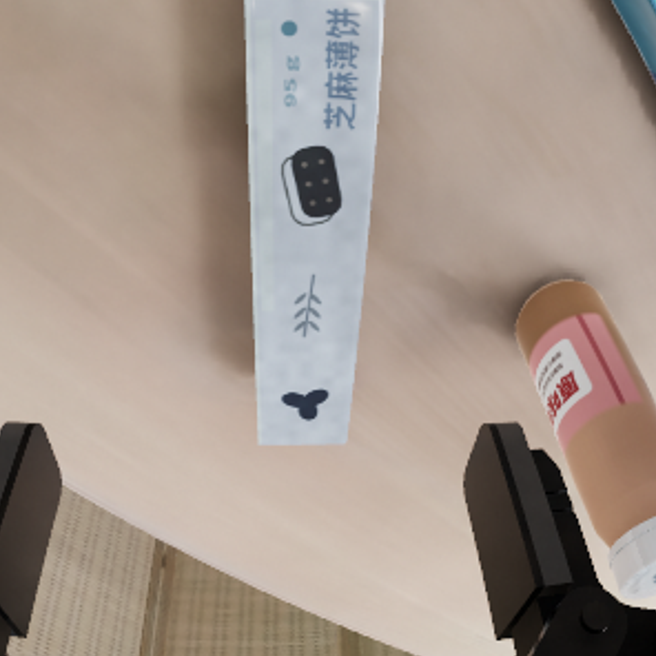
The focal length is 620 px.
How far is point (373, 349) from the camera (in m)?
0.327
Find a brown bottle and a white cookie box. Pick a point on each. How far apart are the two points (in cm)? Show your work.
Brown bottle: at (592, 384), depth ≈ 24.3 cm
White cookie box: at (309, 98), depth ≈ 19.6 cm
Difference in the image plane ≈ 16.2 cm
Depth difference = 24.3 - 19.6 = 4.7 cm
Straight-line distance = sqrt(difference in the image plane^2 + depth difference^2) = sqrt(16.2^2 + 4.7^2) = 16.9 cm
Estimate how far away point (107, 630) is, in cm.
118.5
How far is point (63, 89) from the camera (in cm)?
24.0
